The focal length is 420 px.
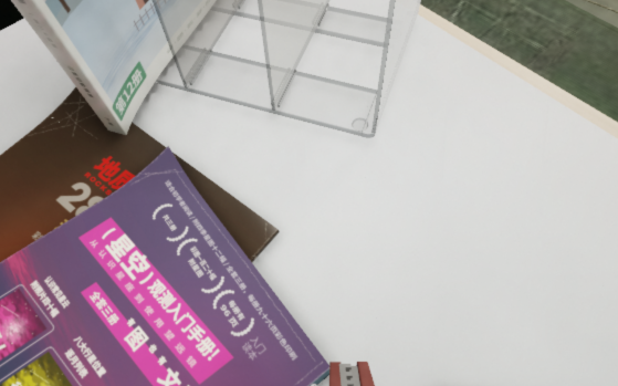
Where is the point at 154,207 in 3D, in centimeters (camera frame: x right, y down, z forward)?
(-10.6, 1.0, 28.6)

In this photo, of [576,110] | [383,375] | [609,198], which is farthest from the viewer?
[576,110]

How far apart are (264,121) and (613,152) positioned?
0.26 meters

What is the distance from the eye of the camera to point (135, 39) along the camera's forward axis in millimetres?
315

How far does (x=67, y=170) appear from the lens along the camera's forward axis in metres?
0.31

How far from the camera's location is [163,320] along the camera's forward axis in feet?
0.82

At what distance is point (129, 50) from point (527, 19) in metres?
1.41

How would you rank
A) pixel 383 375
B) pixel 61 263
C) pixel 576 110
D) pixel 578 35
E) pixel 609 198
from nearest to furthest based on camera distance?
pixel 383 375 → pixel 61 263 → pixel 609 198 → pixel 576 110 → pixel 578 35

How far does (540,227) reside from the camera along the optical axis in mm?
281

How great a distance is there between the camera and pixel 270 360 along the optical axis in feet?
0.78

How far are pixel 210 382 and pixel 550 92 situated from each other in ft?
1.13

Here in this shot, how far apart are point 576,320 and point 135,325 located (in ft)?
0.87

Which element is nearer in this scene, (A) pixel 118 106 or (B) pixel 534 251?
(B) pixel 534 251

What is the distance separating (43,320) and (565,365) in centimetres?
31.0

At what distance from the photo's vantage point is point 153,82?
1.147 feet

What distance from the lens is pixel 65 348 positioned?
9.55 inches

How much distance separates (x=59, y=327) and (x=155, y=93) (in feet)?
0.65

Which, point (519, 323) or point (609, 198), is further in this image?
point (609, 198)

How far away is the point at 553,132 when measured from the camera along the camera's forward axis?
1.044ft

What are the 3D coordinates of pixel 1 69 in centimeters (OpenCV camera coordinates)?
(-27.3, -10.9, 37.8)

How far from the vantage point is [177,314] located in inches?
9.85

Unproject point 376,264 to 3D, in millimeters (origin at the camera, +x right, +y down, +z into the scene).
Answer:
(44, 47, 273)

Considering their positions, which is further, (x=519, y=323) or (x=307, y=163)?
(x=307, y=163)
